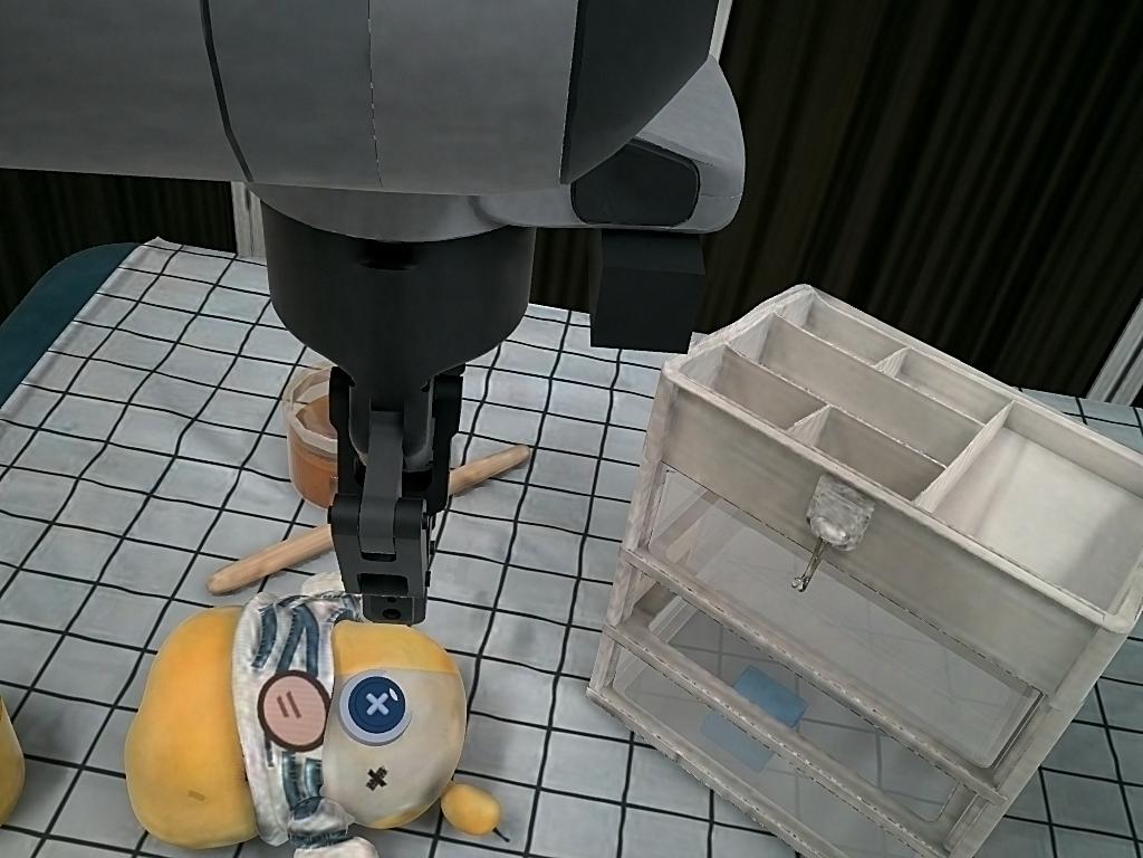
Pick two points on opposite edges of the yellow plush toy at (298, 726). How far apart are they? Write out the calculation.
True span ≈ 16.1 cm
Opposite edges: (125, 764), (464, 690)
Apparent span = √((464 - 125)² + (764 - 690)²) = 347 px
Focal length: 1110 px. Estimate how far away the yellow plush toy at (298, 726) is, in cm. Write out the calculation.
Depth = focal length × true span / apparent span = 1110 × 16.1 / 347 = 51.5 cm
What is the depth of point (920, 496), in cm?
45.0
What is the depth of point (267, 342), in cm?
85.3
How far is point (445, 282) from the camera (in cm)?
28.1
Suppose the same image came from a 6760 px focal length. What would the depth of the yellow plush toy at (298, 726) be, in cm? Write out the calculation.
Depth = focal length × true span / apparent span = 6760 × 16.1 / 347 = 313.6 cm
